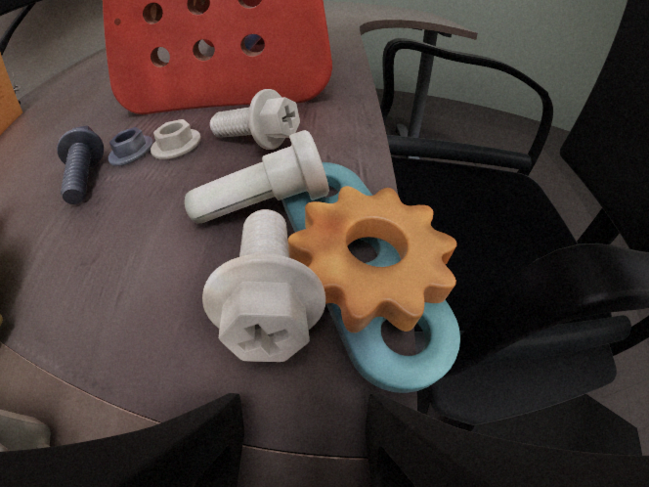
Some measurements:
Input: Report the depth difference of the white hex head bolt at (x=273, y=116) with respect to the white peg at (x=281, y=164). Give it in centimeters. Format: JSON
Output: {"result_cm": 2.8}
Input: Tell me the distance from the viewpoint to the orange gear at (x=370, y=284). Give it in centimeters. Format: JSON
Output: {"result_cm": 8.0}
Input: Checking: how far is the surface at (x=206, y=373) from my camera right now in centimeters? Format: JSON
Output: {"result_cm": 7.8}
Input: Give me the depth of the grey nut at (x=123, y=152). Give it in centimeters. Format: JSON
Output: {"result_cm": 14.4}
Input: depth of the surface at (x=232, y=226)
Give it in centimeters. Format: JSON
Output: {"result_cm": 11.7}
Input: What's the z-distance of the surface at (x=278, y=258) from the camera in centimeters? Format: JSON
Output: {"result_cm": 6.8}
